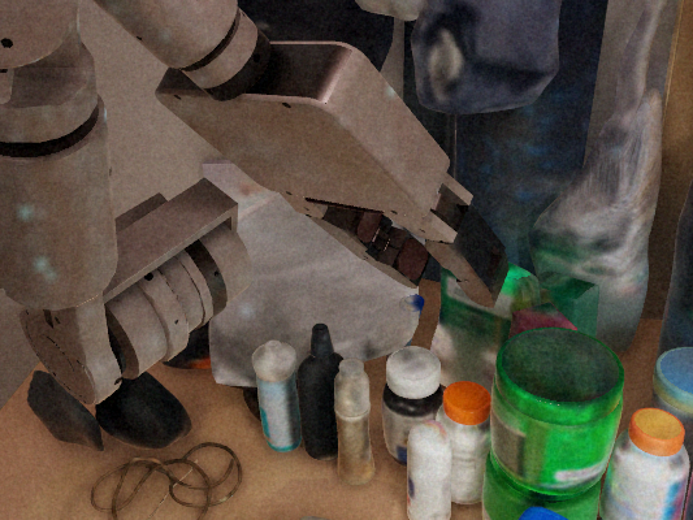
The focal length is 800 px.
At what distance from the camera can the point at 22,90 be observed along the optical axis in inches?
13.87

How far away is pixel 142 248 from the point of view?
0.536 m

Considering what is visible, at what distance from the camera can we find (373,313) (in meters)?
0.812

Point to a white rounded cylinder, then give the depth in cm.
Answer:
[423, 490], 66.8 cm

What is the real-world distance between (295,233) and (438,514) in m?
0.371

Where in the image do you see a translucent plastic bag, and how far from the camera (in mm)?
(602, 220), 777 mm

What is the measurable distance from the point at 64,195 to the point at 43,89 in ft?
0.184

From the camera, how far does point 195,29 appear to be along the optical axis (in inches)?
15.84

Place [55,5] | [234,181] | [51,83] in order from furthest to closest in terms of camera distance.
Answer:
[234,181], [51,83], [55,5]

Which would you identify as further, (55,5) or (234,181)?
(234,181)

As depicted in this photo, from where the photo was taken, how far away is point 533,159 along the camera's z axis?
2.646 ft

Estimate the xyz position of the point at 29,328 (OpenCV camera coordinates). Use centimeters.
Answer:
(-22.0, 4.7, 55.0)

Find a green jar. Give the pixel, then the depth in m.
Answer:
(562,380), 0.584 m

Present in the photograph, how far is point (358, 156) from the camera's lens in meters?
0.450

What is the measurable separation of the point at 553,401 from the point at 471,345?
242 mm

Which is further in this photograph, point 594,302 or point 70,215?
point 594,302

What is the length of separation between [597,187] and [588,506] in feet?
1.040

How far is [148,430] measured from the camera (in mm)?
743

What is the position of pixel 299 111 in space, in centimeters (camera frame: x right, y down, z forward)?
(-2.5, -7.9, 42.5)

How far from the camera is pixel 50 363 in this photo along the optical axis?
563 mm
